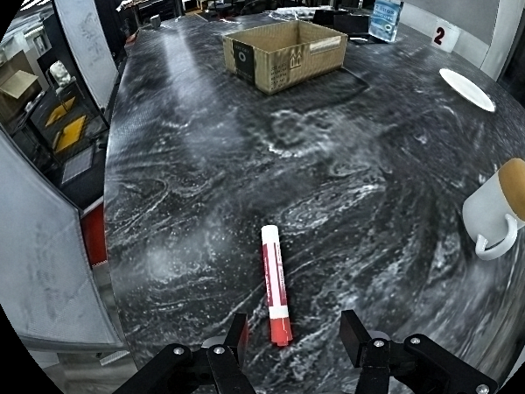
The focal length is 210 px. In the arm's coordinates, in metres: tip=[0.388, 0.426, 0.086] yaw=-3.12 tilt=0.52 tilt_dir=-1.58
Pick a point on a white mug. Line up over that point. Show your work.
White mug: at (508, 199)
Where the gripper would land: (289, 318)
Gap right in the picture ≈ 0.259 m
Gap up in the picture ≈ 0.070 m
Picture right, in the arm's axes = (cos(yaw), sin(yaw)) = (cos(-3.12), sin(-3.12)) = (-1.000, -0.022)
Picture up, in the arm's axes = (-sin(yaw), cos(yaw)) = (0.022, -1.000)
Move = gap right × picture right + gap up × picture up = 0.259 × (-1.000, -0.022) + 0.070 × (0.022, -1.000) = (-0.257, -0.076) m
Goal = tip + move = (0.388, 0.426) + (-0.257, -0.076) = (0.131, 0.350) m
Length of the move = √((-0.257)² + (-0.076)²) = 0.268 m
Lined up already (within 0.02 m)? 0.268 ≥ 0.02, so no
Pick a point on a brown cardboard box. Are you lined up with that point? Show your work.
Brown cardboard box: at (294, 55)
Where the gripper would land: (289, 318)
Gap right in the picture ≈ 0.017 m
Gap up in the picture ≈ 0.383 m
Picture right, in the arm's axes = (cos(yaw), sin(yaw)) = (cos(-3.12), sin(-3.12)) = (-1.000, -0.022)
Picture up, in the arm's axes = (-sin(yaw), cos(yaw)) = (0.022, -1.000)
Move = gap right × picture right + gap up × picture up = 0.017 × (-1.000, -0.022) + 0.383 × (0.022, -1.000) = (-0.009, -0.383) m
Goal = tip + move = (0.388, 0.426) + (-0.009, -0.383) = (0.379, 0.043) m
Length of the move = √((-0.009)² + (-0.383)²) = 0.383 m
Lined up (within 0.02 m)? 0.383 ≥ 0.02, so no
